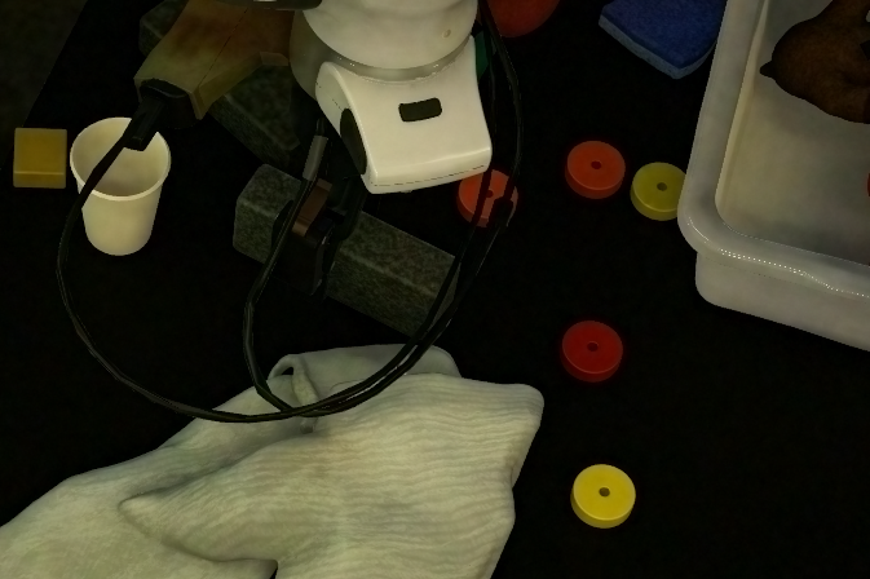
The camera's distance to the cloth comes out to 5.0 feet.
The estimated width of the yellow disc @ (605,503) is 0.1 feet.
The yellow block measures 0.1 feet across.
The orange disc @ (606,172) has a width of 0.1 feet.
